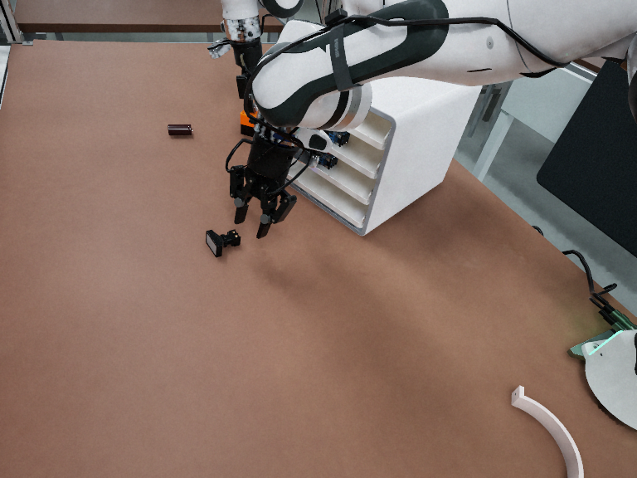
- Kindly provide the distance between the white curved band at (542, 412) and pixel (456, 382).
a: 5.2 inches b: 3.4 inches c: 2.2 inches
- a: 5.2 inches
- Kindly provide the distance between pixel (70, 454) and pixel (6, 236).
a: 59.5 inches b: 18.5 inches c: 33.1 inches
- b: 18.5 inches
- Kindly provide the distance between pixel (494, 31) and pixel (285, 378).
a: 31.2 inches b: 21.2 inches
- b: 21.2 inches
